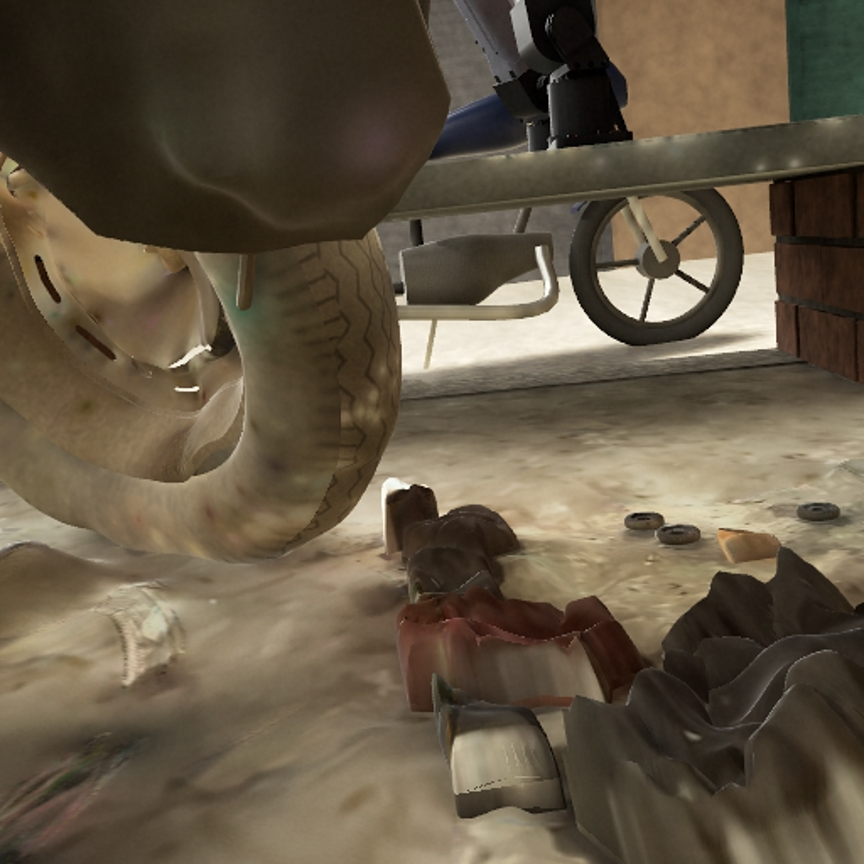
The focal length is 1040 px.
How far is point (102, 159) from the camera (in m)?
0.362
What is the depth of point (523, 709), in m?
0.417
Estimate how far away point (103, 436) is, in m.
0.772
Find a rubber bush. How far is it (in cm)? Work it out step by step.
Position in the image: (691, 530)
Endpoints: (654, 534), (700, 534)
Apparent span = 700 - 654 = 46 px
Actual span ≈ 2.9 cm
Depth = focal length × actual span / apparent span = 1040 × 2.9 / 46 = 65.6 cm
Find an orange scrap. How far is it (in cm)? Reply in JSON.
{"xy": [734, 540], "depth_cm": 62.2}
